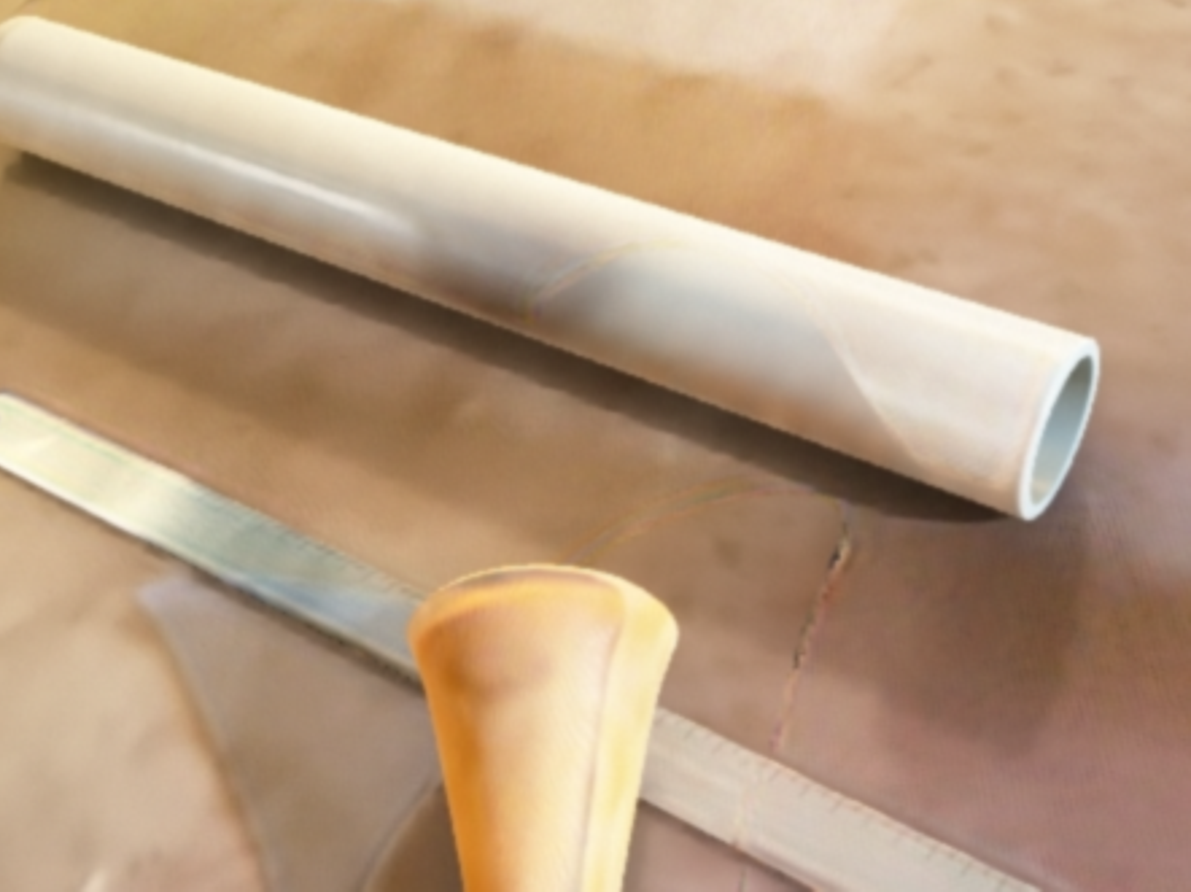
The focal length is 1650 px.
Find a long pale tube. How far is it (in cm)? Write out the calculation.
Position in the image: (405, 195)
Edge pixels: (502, 325), (552, 175)
Size in the image = sqrt((552 - 502)**2 + (325 - 175)**2) = 158 px
Physical size ~ 5.8 cm
Distance = focal length * physical size / size in the image = 1650 * 5.8 / 158 = 60.6 cm
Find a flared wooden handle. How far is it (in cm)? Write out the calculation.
Position in the image: (551, 758)
Edge pixels: (434, 728), (649, 728)
Size in the image = 649 - 434 = 215 px
Physical size ~ 5.9 cm
Distance = focal length * physical size / size in the image = 1650 * 5.9 / 215 = 45.3 cm
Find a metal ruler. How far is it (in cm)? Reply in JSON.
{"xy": [119, 489], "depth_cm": 60.8}
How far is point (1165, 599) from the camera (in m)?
0.501
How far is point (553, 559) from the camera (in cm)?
55.3
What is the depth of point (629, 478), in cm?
57.2
